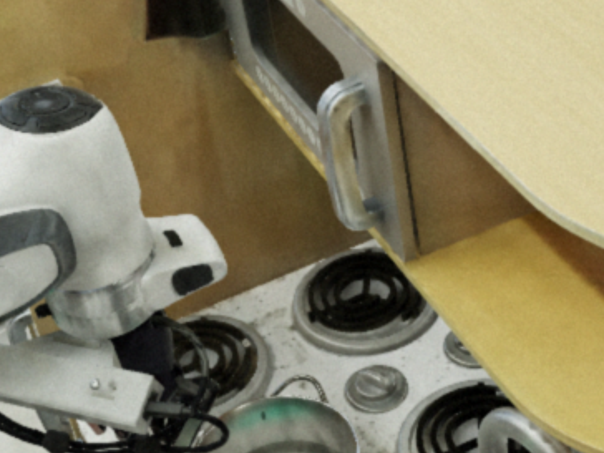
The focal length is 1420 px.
Operator: Depth-wise, pixel column 475, row 281 or pixel column 72, row 78: which comes first? Tell me briefly.
Robot: Should be pixel column 475, row 281.
Operator: Depth-wise, pixel column 90, row 175 or pixel column 133, row 29: which comes first? Tell me briefly.
Robot: Should be pixel column 90, row 175.
Operator: Quick one: depth of pixel column 301, row 146? Tell me briefly.
Robot: Roughly 1.076m from the viewpoint.
Operator: Between pixel column 284, row 34 and pixel column 515, row 448, how far is it? Tell me briefly.
Robot: My estimate is 0.373m.
